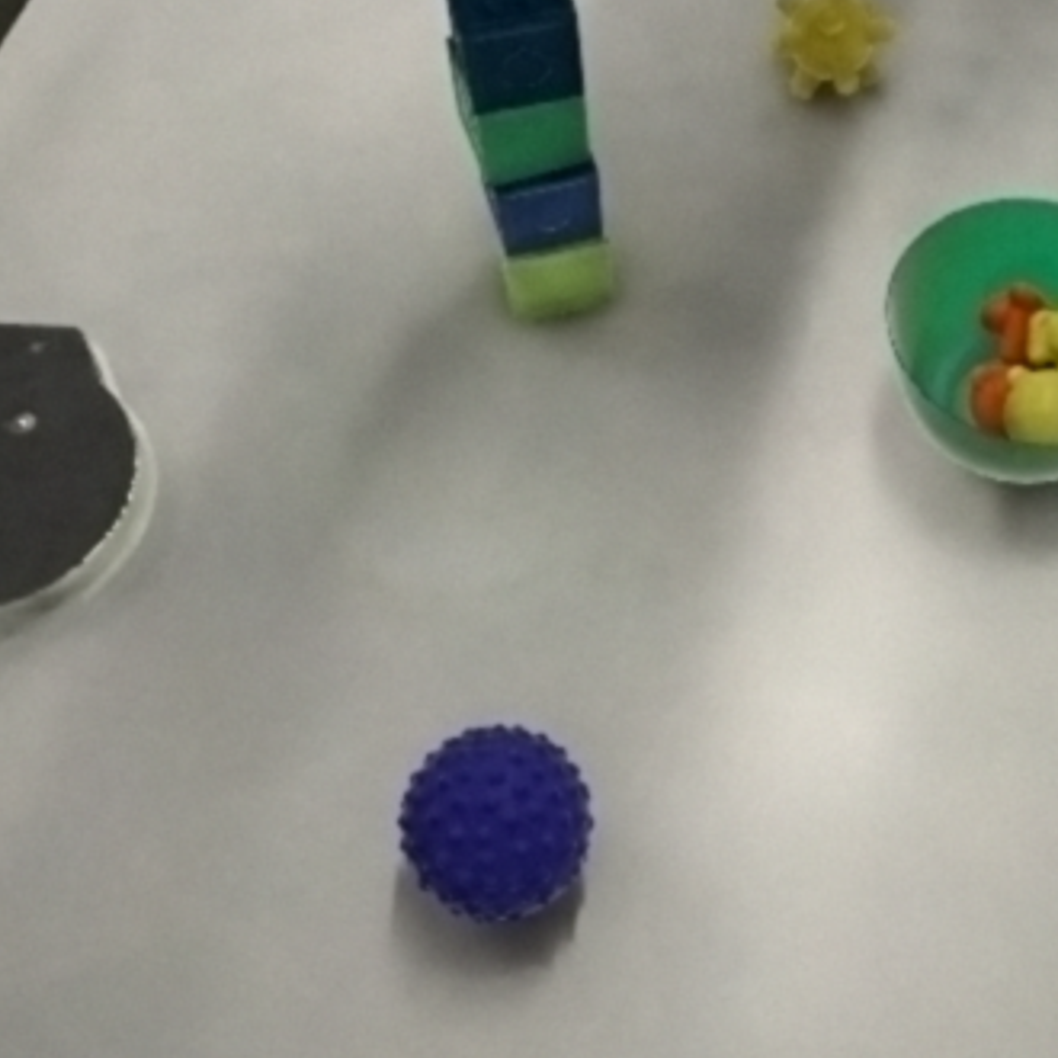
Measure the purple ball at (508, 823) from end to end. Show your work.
Actual span ≈ 8.4 cm
Opposite edges: (397, 823), (593, 823)
Span in the image = 593 - 397 = 196 px
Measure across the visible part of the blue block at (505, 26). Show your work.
Actual span ≈ 5.6 cm
Opposite edges: (452, 36), (576, 13)
Span in the image = √((576 - 452)² + (36 - 13)²) = 126 px
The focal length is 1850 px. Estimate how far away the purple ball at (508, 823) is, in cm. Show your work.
Depth = focal length × actual span / span in the image = 1850 × 8.4 / 196 = 79.3 cm
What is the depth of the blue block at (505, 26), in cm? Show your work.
Depth = focal length × actual span / span in the image = 1850 × 5.6 / 126 = 82.2 cm
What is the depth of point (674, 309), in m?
1.016
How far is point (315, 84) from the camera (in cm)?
109.0
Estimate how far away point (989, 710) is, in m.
0.898
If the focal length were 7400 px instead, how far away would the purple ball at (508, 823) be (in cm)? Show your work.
Depth = focal length × actual span / span in the image = 7400 × 8.4 / 196 = 317.1 cm
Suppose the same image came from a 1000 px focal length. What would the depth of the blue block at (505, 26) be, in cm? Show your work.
Depth = focal length × actual span / span in the image = 1000 × 5.6 / 126 = 44.4 cm
